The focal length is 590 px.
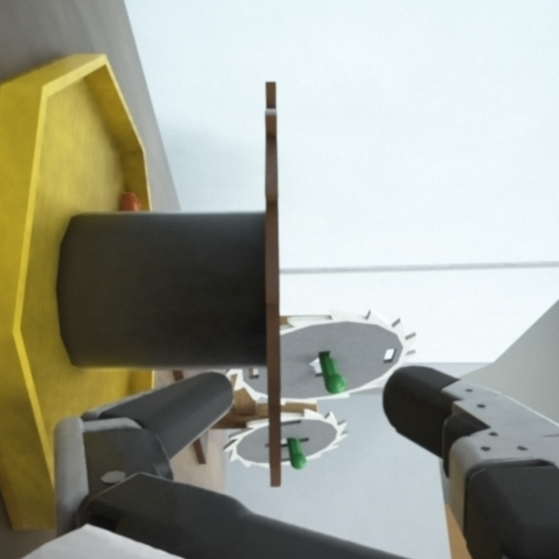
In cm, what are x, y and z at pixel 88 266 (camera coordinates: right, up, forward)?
(-6.9, 0.5, 21.5)

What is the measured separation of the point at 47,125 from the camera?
8.14 inches

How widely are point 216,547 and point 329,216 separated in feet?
1.62

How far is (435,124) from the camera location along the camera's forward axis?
44.7 centimetres

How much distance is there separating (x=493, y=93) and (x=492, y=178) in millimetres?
106

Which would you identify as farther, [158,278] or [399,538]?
[399,538]

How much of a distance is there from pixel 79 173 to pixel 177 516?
0.18m

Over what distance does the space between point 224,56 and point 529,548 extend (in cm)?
35.7

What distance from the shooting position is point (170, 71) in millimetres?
396

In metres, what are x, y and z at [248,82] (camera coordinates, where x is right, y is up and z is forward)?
(-0.021, 0.135, 0.406)

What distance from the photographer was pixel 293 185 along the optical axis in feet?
1.69

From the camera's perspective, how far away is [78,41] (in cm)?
25.5

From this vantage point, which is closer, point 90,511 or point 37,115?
point 90,511

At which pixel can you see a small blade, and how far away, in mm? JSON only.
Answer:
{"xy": [329, 434], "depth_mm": 614}

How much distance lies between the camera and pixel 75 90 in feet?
0.78

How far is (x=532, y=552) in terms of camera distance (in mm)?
88

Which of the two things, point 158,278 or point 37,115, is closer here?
point 37,115

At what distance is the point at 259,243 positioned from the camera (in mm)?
218
